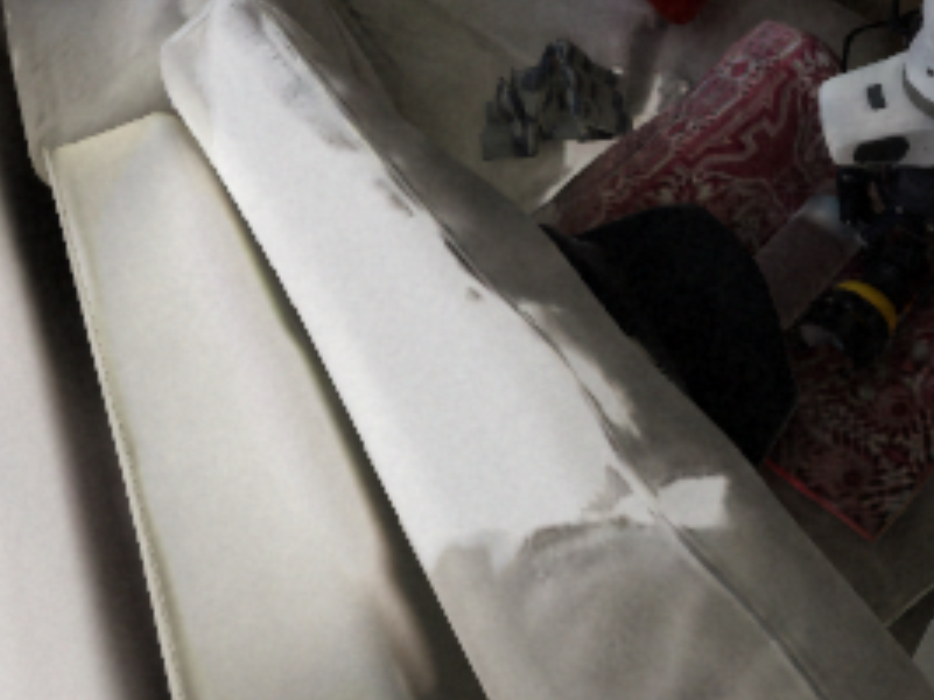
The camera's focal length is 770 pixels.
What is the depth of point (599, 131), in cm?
94.2
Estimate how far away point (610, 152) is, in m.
0.76
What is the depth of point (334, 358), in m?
0.42
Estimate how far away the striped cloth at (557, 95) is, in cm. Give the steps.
Real span ≈ 18.3 cm
Endpoints: (487, 109), (629, 81)
Span in pixels = sqrt((629 - 487)^2 + (109 - 81)^2) = 145 px
Depth = focal length * real span / span in pixels = 770 * 18.3 / 145 = 97.2 cm
